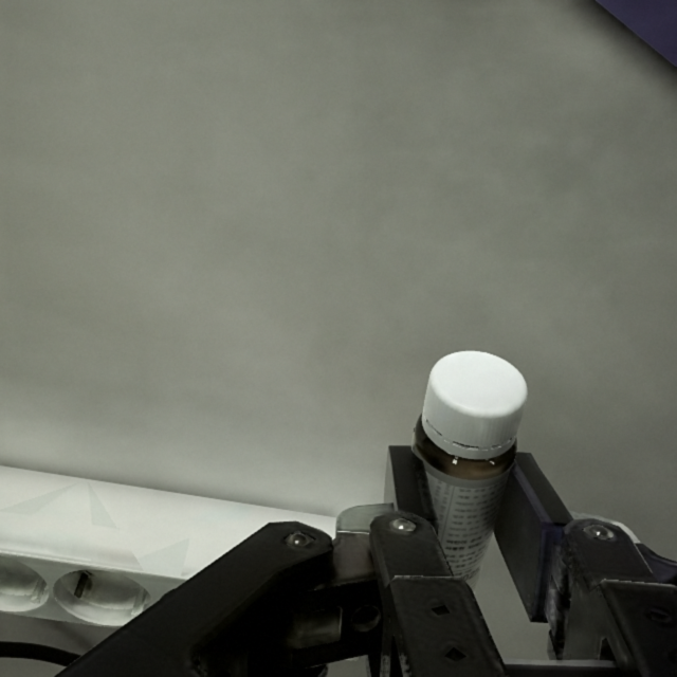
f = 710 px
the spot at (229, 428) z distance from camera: 29 centimeters
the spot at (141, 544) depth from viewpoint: 29 centimeters
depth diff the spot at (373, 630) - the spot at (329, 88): -8 centimeters
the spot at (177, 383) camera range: 27 centimeters
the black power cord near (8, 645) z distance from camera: 34 centimeters
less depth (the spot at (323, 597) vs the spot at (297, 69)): the spot at (323, 597)
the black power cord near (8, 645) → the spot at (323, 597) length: 30 centimeters
